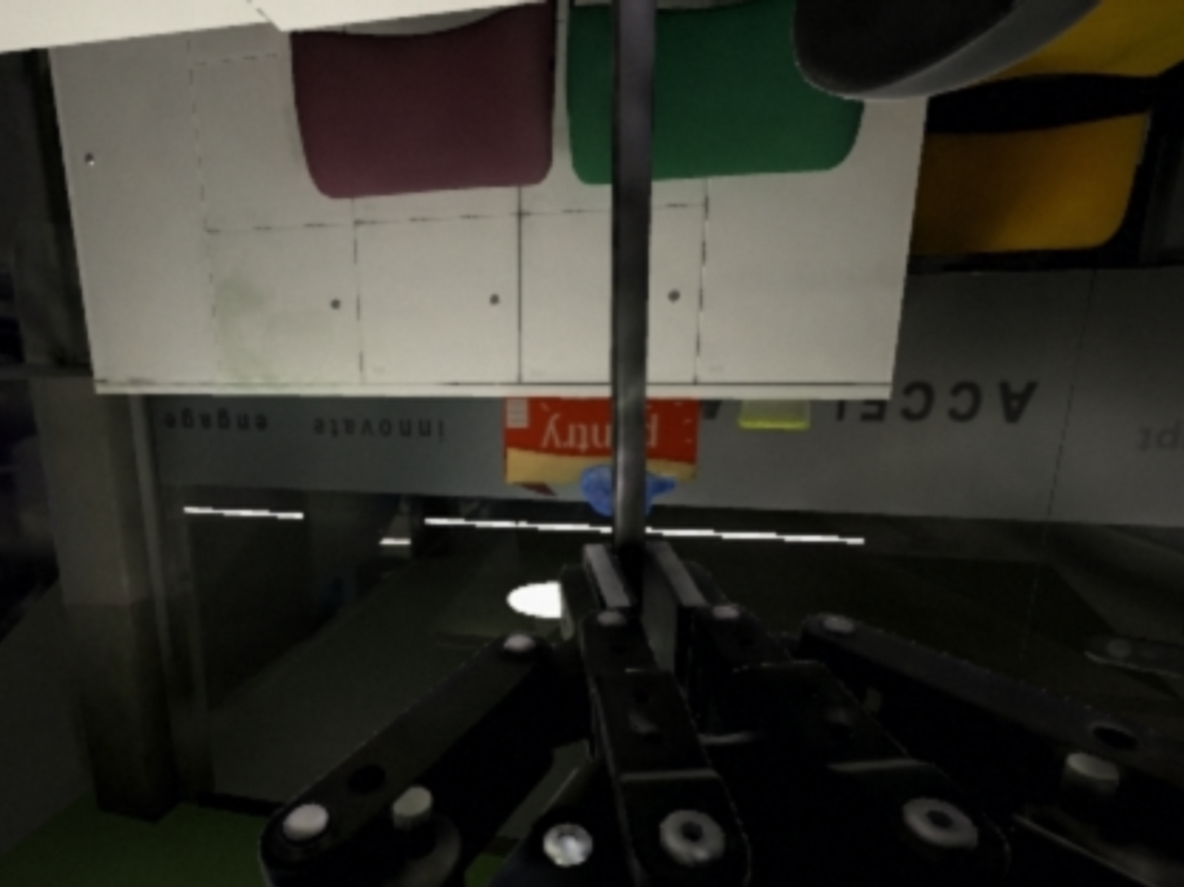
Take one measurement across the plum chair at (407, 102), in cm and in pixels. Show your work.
Physical span ≈ 47.8 cm
Edges: (296, 110), (555, 92)
Apparent span = sqrt((555 - 296)^2 + (110 - 92)^2) = 260 px
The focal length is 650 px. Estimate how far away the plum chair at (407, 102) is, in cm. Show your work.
Distance from the camera = focal length * physical span / apparent span = 650 * 47.8 / 260 = 119.5 cm
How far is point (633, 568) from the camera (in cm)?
15.9
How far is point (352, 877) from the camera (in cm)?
7.8
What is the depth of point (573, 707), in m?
0.118
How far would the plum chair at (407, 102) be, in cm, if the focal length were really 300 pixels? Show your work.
Distance from the camera = focal length * physical span / apparent span = 300 * 47.8 / 260 = 55.2 cm
